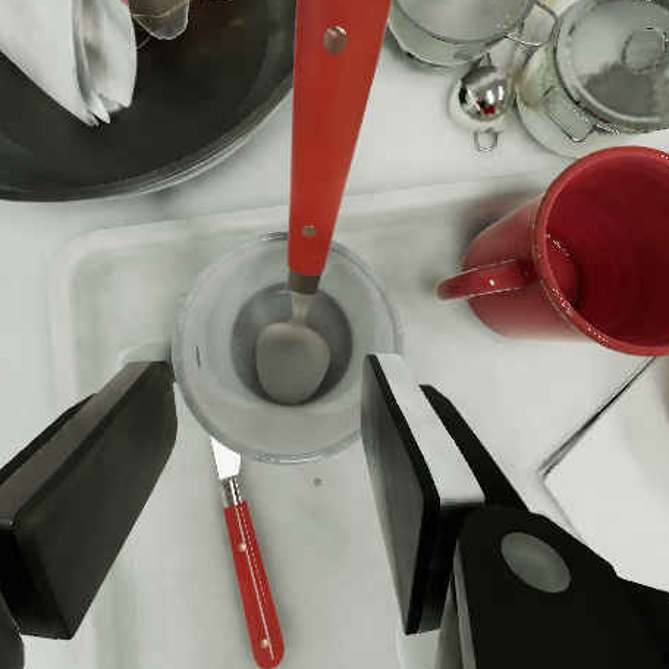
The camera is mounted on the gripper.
Say the depth of the small steel colander seen at (430,16). In inches, please. A rough figure will do.
9
Tell me how far it is between the small steel colander seen at (430,16) and the red mug seen at (650,211). In inches, please. A rough figure will do.
8
Which sits further from the lens, the spot at pixel (567,250) or the red mug seen at (650,211)?
spot at pixel (567,250)
quick check: the red handled knife seen at (251,590) or the red-handled spoon seen at (332,88) closer to cam?
red-handled spoon
